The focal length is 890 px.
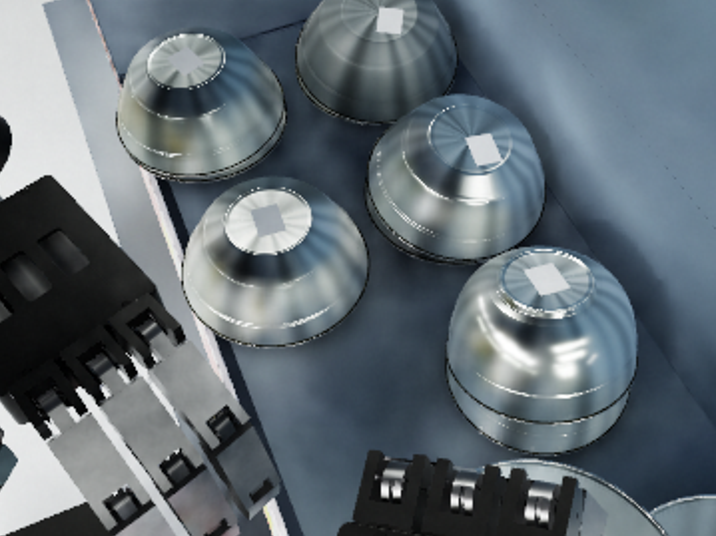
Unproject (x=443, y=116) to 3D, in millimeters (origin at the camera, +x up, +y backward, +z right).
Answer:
(124, -732, 70)

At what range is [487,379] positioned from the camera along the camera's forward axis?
24.42 inches

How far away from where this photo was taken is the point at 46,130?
6.851 ft

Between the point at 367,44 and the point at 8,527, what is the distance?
1.18m

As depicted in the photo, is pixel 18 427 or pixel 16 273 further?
pixel 18 427

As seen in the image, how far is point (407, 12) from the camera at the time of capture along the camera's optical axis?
813 millimetres

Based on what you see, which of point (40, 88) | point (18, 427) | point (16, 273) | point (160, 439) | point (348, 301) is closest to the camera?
point (160, 439)

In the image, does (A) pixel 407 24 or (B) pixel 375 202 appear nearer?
(B) pixel 375 202

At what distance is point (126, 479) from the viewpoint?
46.3cm

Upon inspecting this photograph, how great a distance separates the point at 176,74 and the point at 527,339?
0.39m

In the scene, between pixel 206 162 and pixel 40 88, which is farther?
pixel 40 88

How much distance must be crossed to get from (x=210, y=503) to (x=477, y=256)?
13.02 inches

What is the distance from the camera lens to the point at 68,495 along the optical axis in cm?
158.7

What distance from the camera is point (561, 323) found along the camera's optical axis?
1.962ft

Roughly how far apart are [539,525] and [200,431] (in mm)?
204

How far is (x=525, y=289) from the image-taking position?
2.027 feet

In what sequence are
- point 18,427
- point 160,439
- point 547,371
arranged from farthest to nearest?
1. point 18,427
2. point 547,371
3. point 160,439

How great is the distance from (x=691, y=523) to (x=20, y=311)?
0.43 meters

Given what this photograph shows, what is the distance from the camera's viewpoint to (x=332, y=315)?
0.71 m

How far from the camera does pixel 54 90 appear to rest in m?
2.16

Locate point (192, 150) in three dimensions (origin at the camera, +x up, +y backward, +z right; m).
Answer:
(0.103, -0.782, -0.144)

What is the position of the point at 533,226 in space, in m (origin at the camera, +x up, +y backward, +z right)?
(0.036, -0.760, 0.149)

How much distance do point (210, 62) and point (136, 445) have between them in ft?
1.36
